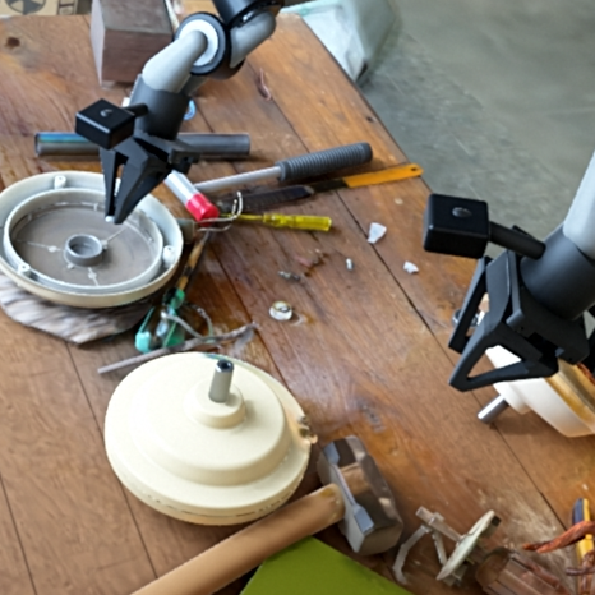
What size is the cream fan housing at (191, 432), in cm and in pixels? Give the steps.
Real size: about 17.9 cm
Edges: (111, 400), (302, 477)
Apparent size = sqrt((302 - 111)^2 + (477 - 400)^2) = 206 px
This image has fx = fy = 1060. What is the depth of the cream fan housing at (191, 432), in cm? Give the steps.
Distance from the camera = focal length * real size / apparent size = 1060 * 17.9 / 206 = 92.1 cm
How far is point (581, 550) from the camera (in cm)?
96.4
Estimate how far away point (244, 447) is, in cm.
89.4
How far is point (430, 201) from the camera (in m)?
0.72
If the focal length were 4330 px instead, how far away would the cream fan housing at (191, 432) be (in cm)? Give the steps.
Distance from the camera = focal length * real size / apparent size = 4330 * 17.9 / 206 = 376.2 cm
